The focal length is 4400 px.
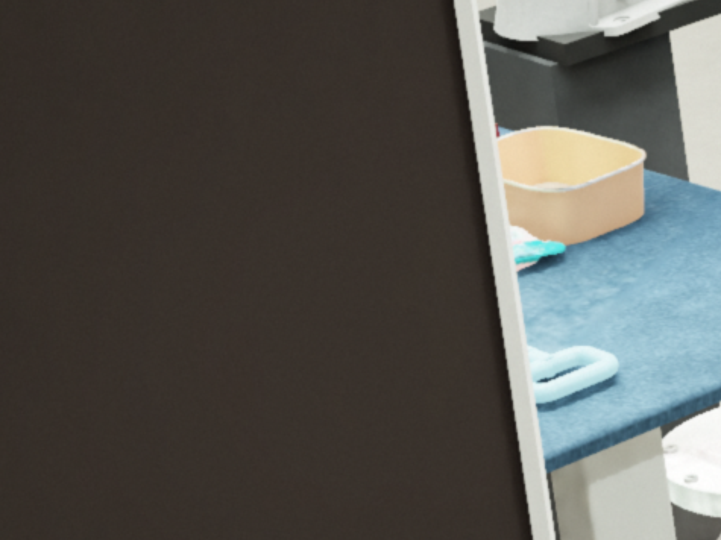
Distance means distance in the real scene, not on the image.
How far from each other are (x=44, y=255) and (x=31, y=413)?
0.385 ft

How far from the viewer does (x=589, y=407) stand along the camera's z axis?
3.362 m

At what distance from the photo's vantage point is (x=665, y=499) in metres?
3.499

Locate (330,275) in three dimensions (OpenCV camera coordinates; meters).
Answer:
(-0.021, 0.004, 3.068)

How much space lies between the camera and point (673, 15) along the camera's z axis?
13.919 ft

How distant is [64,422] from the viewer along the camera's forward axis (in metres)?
3.086

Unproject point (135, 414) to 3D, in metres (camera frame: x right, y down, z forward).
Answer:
(-0.158, 0.102, 3.089)

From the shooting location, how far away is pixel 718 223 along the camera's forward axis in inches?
145.85

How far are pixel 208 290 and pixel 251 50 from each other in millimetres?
175

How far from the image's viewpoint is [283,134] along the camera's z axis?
3.031 m

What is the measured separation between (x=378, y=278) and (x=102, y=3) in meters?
0.278

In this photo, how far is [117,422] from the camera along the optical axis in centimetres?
309.0

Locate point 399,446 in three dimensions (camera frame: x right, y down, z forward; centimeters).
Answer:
(2.8, 12.5, 311.5)

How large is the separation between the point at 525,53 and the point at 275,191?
1232 mm

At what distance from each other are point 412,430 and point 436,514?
0.223 feet

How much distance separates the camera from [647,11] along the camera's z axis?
13.874ft

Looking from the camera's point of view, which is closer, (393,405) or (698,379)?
(393,405)

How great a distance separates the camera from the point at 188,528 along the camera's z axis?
10.240ft

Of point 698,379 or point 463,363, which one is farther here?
point 698,379

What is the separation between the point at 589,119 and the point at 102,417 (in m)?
1.241
